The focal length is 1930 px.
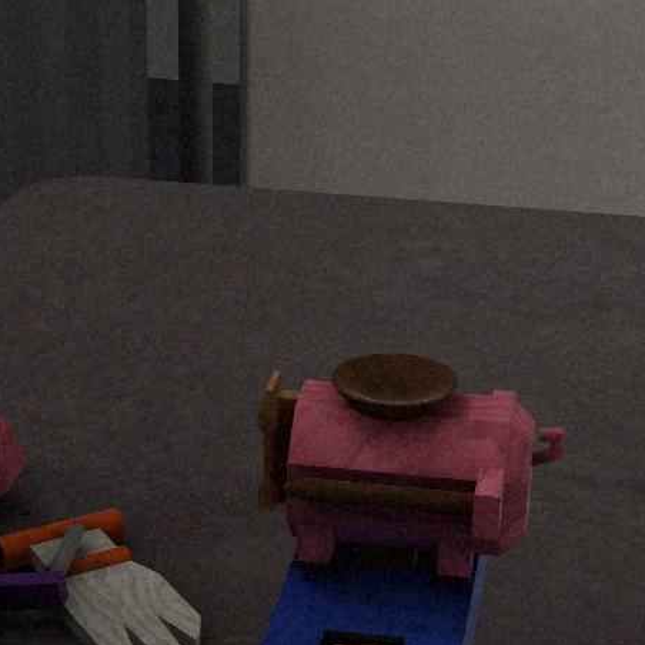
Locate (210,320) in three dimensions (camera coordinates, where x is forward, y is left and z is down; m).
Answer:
(1.073, 0.062, -0.001)

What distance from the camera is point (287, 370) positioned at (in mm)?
1011

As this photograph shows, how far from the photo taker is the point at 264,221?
4.029 ft

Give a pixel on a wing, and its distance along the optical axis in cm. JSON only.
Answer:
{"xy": [100, 578], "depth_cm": 78.5}

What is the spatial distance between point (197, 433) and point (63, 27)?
736 millimetres

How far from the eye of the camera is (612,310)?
3.606 feet

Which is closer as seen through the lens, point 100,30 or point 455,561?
point 455,561

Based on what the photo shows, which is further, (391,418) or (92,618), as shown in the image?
(92,618)

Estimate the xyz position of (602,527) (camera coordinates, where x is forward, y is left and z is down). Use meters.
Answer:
(0.856, -0.125, 0.091)

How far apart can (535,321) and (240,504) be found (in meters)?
0.28

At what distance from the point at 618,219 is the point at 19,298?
0.40 metres

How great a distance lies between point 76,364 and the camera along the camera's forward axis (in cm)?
101.3

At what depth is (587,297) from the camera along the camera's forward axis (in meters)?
1.12

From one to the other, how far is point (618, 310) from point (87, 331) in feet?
0.99

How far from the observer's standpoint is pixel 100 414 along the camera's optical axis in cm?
95.7

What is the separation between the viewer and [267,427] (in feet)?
1.87

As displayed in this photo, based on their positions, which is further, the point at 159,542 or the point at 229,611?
the point at 159,542

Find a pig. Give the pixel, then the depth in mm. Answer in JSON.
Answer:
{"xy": [363, 457], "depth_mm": 558}

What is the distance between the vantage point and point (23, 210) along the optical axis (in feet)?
4.06
